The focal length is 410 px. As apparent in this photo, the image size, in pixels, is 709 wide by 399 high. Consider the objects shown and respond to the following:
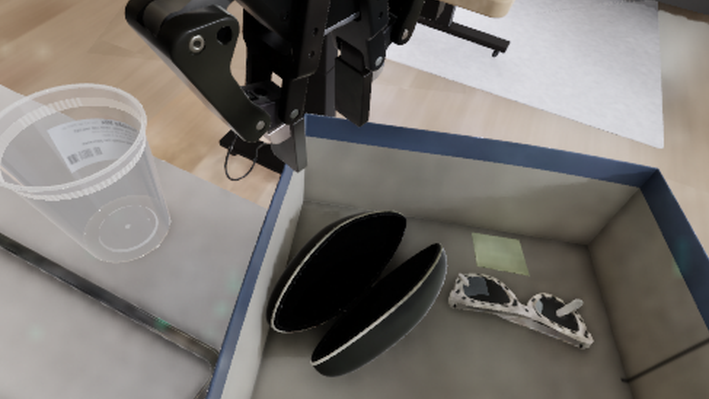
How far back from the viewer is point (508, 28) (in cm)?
184.1

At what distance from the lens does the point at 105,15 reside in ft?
5.458

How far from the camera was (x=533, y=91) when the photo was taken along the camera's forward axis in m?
1.582

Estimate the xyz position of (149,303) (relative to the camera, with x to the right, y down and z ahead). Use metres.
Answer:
(-0.191, 0.097, 0.386)

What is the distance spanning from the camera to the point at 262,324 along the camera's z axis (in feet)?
0.993

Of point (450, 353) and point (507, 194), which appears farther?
point (507, 194)

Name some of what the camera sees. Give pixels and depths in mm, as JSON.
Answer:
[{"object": "clear plastic tub", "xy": [60, 156], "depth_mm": 380}, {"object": "spotted sunglasses", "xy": [568, 326], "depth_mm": 347}]

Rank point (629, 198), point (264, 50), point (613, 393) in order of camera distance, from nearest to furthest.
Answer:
1. point (264, 50)
2. point (613, 393)
3. point (629, 198)

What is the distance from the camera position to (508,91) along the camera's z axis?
1.570 meters

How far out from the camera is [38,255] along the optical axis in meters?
0.393

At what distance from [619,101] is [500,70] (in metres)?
0.465

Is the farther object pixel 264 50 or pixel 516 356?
pixel 516 356

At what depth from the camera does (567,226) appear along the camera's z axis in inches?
16.09

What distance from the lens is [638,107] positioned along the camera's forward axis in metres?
1.575

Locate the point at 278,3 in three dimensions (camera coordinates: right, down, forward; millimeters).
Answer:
(-25, -66, 139)

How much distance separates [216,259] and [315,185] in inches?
4.95

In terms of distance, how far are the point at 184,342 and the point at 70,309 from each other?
11.6cm

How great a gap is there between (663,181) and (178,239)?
1.466 ft
